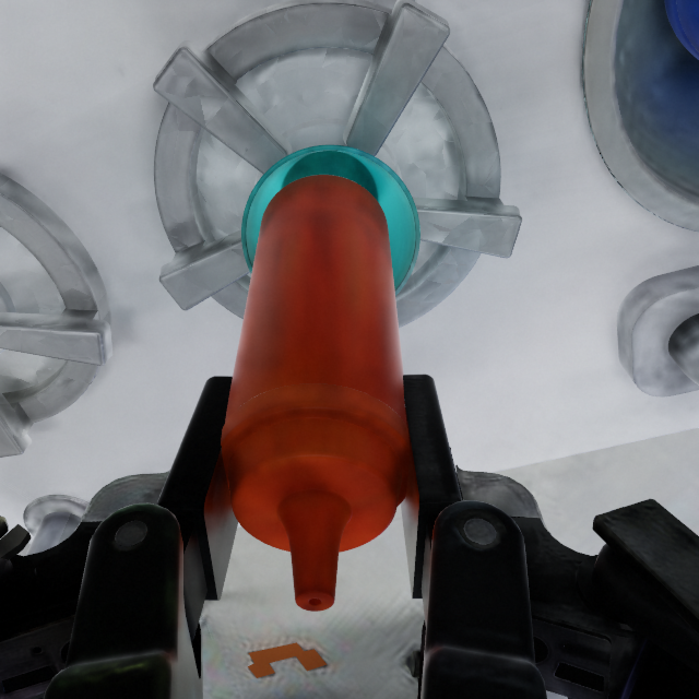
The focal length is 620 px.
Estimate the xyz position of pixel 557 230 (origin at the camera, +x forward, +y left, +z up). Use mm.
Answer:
(257, -87, 49)

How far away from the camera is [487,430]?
12.54 inches

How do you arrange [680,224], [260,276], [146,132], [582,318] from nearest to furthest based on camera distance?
[260,276]
[146,132]
[680,224]
[582,318]

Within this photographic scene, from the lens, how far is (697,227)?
25.4cm

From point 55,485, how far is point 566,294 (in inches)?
11.00

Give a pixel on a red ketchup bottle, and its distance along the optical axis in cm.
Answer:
[321, 272], 12.6 cm

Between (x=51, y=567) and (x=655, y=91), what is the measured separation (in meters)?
0.298

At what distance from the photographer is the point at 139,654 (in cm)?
6.5

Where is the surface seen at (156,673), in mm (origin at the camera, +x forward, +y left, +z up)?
(61, 19, -32)

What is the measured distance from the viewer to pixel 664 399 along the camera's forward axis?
12.19 inches

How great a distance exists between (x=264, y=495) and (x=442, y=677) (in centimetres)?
4.5

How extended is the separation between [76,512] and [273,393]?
0.951ft

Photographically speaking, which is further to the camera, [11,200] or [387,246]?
[11,200]

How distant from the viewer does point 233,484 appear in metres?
0.099

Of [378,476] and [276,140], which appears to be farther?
[276,140]

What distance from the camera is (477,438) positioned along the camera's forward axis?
321 millimetres

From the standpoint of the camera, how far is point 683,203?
9.74 inches

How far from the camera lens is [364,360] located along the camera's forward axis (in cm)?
10.8
